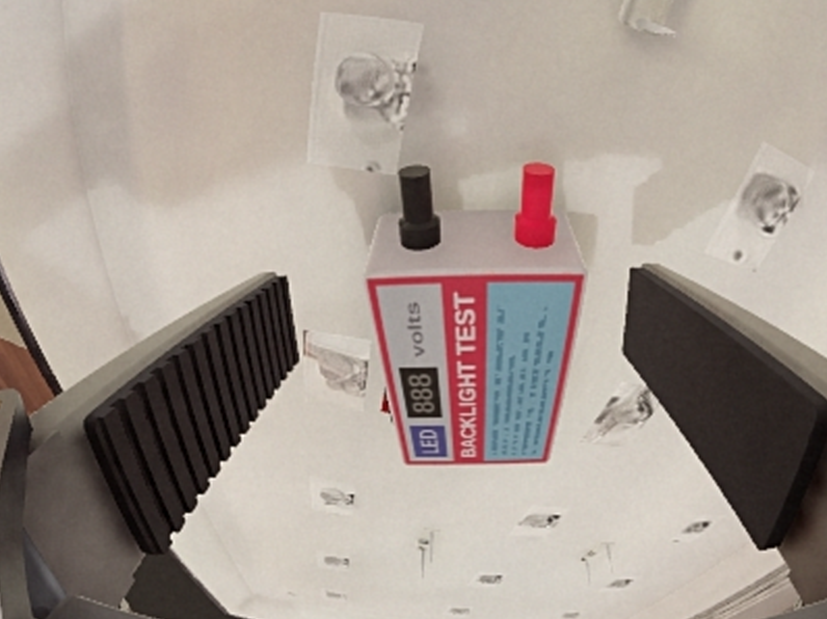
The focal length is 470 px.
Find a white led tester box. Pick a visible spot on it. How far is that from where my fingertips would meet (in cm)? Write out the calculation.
Where the fingertips would meet: pixel (459, 296), depth ≈ 11.0 cm
White led tester box: pixel (474, 399), depth ≈ 14.6 cm
Ahead = object depth - fingertip depth = 14.6 - 11.0 = 3.6 cm
Right of the fingertips ≈ 0.6 cm
Down from the fingertips ≈ 2.6 cm
Distance = √(ahead² + right² + down²) = √(3.6² + 0.6² + 2.6²) = 4.5 cm
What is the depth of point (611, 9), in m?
0.086
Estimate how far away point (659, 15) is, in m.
0.084
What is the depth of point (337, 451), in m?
0.229
